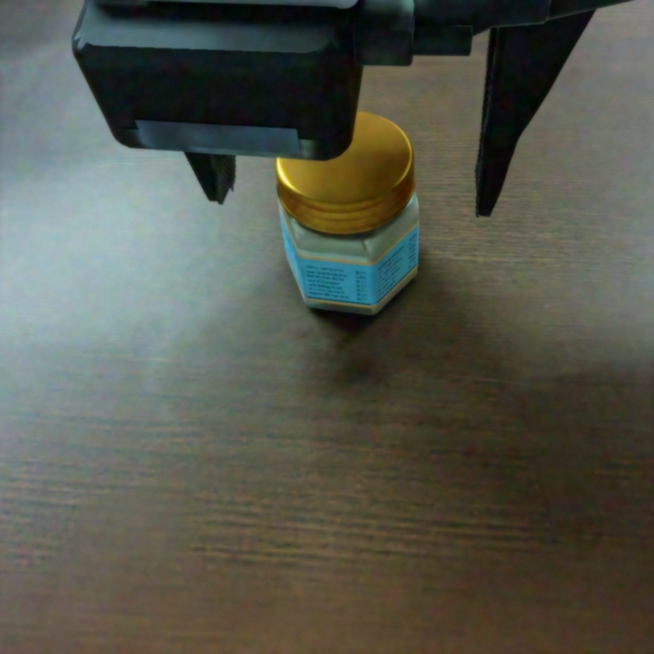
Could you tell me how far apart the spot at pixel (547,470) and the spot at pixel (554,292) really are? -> 6.4 cm.
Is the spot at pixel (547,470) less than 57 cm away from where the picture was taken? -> Yep.
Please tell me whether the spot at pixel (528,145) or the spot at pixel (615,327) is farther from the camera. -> The spot at pixel (528,145).
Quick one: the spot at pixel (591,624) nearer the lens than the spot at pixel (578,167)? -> Yep.
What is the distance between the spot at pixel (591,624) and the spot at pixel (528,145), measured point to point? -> 17.4 cm.
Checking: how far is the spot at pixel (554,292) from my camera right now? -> 28.1 cm.
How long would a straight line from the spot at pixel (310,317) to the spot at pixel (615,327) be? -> 9.5 cm.
